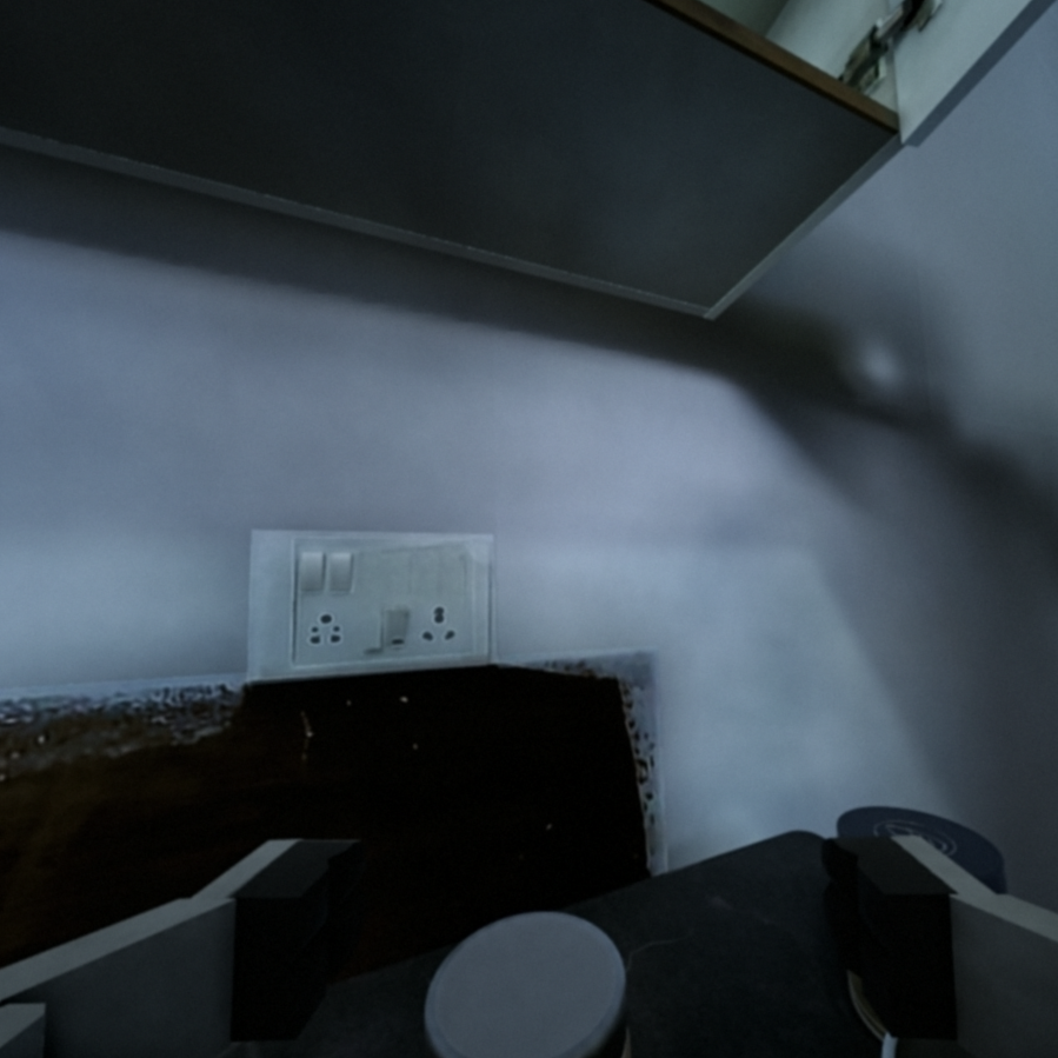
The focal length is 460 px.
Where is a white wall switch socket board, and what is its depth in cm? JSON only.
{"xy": [319, 605], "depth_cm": 47.3}
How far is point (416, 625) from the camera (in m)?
0.508
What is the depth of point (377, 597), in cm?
49.5
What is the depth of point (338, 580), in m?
0.478
